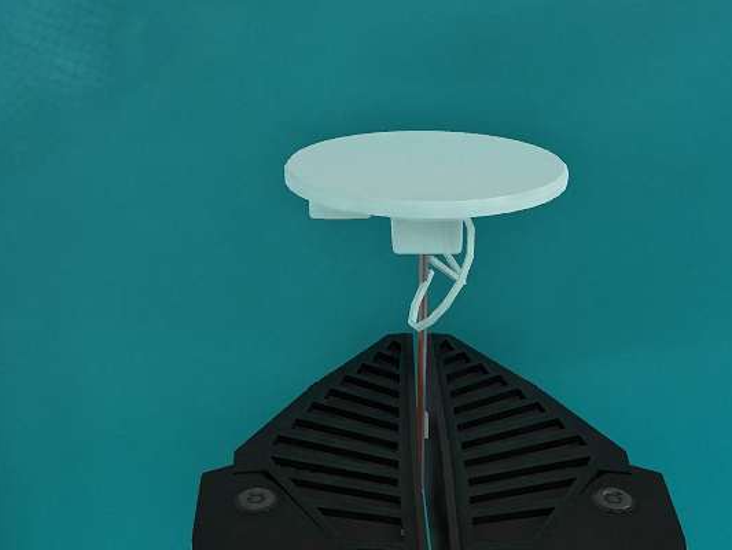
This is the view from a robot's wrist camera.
Estimate the distance that separates pixel (611, 486) and the led strip at pixel (440, 197). Measure in mm.
Answer:
44
What is the direct line distance between pixel (637, 481) and pixel (518, 479)? Measure in mm.
Answer:
16
please estimate depth for the led strip at pixel (440, 197)
Measure in mm.
Answer:
141
the depth at pixel (611, 486)? Measure in mm.
Answer:
140
I need to know: is pixel (378, 454) over 300mm from the camera?
Answer:
No.
what's the real distance pixel (361, 402) to pixel (540, 458)
Measure in mm.
Answer:
29
How far is pixel (287, 165) from pixel (378, 454)? Measure in mm.
Answer:
44
